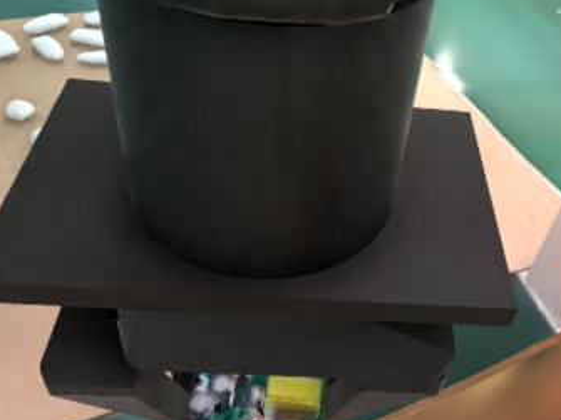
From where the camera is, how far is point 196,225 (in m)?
0.121

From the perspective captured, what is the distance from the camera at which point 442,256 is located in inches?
5.23

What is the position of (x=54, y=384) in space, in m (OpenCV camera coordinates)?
(-0.046, 0.036, 0.144)

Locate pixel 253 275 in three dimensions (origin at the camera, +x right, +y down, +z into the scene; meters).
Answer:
(-0.005, 0.012, 0.127)

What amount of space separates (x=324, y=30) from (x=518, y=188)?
401 mm

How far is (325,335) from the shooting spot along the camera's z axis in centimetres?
13.9

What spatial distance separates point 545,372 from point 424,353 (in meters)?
0.183

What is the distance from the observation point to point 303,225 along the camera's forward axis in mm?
118

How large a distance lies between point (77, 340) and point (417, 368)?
7.4cm

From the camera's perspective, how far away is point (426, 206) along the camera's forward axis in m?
0.144

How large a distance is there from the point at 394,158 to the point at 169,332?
0.184ft

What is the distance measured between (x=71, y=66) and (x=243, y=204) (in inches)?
17.97

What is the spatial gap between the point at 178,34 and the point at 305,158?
0.027m

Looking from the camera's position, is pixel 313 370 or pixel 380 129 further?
pixel 313 370

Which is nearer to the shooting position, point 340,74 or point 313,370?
point 340,74

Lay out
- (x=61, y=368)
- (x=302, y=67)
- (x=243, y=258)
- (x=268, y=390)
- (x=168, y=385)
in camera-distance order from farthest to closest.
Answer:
(x=268, y=390), (x=168, y=385), (x=61, y=368), (x=243, y=258), (x=302, y=67)

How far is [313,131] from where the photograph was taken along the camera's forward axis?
0.341ft

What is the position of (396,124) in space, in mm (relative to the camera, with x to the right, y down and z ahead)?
(20, -15, 115)

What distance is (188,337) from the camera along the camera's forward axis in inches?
5.38

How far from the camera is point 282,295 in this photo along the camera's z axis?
0.410ft

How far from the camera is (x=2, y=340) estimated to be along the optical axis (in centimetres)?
35.3

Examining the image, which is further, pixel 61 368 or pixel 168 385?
pixel 168 385

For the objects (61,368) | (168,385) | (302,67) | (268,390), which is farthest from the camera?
(268,390)
